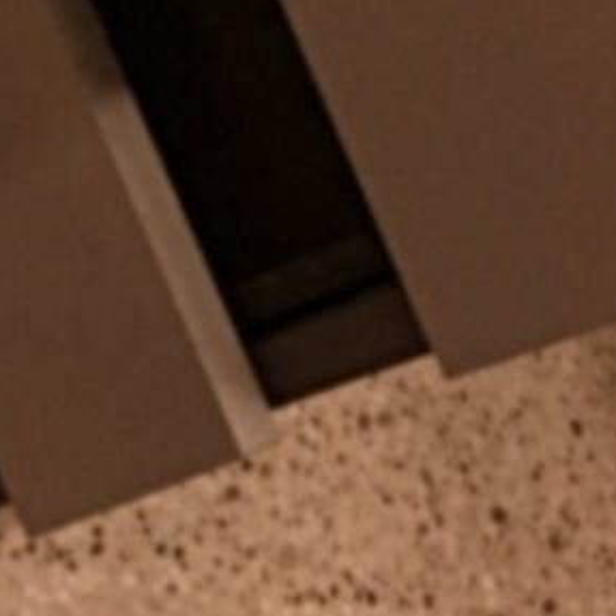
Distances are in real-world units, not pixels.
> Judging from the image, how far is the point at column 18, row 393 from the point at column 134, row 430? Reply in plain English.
Looks like 6.1 cm.
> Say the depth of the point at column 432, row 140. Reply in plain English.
42.2 cm.
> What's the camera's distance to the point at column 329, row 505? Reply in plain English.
Around 83.2 cm.
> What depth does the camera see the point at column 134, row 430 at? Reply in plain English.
54.3 cm from the camera.
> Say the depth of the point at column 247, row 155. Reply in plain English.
Maybe 67.1 cm.
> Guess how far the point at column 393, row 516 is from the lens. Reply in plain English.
That's 86.0 cm.
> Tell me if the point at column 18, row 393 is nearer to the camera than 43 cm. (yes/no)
no
